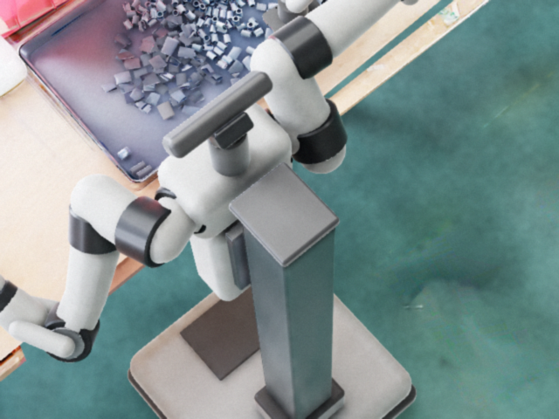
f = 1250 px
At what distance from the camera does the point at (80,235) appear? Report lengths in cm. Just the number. 192
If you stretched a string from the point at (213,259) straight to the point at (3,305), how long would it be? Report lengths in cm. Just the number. 35
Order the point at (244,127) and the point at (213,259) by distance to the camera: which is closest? point at (244,127)
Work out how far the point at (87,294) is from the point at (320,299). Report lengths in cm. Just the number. 38
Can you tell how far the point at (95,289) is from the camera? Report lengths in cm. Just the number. 198
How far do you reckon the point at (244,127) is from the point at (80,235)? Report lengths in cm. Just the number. 34
